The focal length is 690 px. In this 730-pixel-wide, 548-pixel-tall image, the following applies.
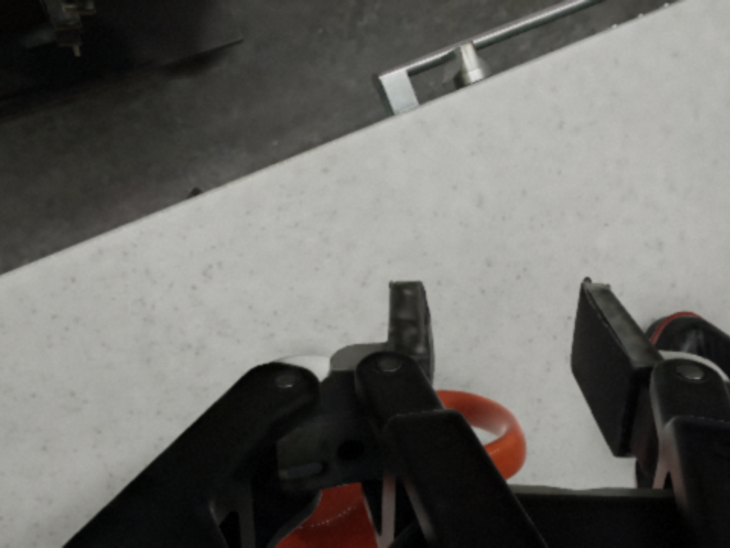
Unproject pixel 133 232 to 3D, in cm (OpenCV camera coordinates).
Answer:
(-9.7, -1.7, 28.7)

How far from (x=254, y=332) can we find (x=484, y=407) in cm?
10.5

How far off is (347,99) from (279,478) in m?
1.138

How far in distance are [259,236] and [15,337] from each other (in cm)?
10.6

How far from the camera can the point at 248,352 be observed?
304mm

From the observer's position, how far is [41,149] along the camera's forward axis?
1065 millimetres

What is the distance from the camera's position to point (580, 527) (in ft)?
0.296

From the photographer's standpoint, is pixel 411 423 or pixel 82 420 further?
pixel 82 420

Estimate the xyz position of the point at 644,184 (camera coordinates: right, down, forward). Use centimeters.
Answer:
(14.7, -4.7, 36.2)

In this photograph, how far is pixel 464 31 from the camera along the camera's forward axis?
126.6cm

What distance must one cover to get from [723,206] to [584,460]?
0.520 ft

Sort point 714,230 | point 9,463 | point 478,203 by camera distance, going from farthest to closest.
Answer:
point 714,230 > point 478,203 > point 9,463

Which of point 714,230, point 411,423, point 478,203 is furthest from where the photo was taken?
point 714,230

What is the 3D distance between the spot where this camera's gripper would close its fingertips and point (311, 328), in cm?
15.3

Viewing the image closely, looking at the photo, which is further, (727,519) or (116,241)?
(116,241)

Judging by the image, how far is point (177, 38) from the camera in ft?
3.364

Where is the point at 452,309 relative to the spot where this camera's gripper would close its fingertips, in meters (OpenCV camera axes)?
(0.010, 0.006, 0.162)

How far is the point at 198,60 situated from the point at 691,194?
93.2cm

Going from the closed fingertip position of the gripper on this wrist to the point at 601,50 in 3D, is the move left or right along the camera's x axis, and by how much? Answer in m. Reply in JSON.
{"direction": "right", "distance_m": 0.088}

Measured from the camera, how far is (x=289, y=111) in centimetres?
117.7

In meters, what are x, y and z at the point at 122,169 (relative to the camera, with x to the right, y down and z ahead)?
(-0.389, -0.167, 1.102)

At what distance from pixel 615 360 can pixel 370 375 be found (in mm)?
53

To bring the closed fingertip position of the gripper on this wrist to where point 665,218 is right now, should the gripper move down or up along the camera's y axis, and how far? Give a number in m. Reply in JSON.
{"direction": "up", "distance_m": 0.041}

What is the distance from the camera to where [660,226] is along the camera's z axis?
36.7 cm

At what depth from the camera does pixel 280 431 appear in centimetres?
11.1

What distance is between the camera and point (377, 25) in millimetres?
1215
